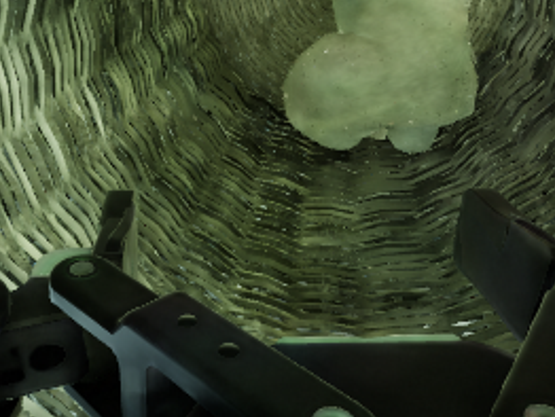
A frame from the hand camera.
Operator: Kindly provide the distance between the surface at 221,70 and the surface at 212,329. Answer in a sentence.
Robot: The direct distance between the surface at 221,70 and the surface at 212,329 works out to 32.6 centimeters.
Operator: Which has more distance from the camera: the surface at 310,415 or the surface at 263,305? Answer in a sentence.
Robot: Of the surface at 263,305 and the surface at 310,415, the more distant from the viewpoint is the surface at 263,305.
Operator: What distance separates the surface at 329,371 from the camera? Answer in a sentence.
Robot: In camera coordinates, the surface at 329,371 has a depth of 9.7 centimeters.
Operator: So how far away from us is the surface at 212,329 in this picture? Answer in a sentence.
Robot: The scene depth at the surface at 212,329 is 9.2 centimeters.
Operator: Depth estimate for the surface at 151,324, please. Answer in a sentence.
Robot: The scene depth at the surface at 151,324 is 9.2 centimeters.
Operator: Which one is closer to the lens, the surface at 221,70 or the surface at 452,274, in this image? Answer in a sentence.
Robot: When the surface at 221,70 and the surface at 452,274 are compared by distance to the camera, the closer is the surface at 452,274.
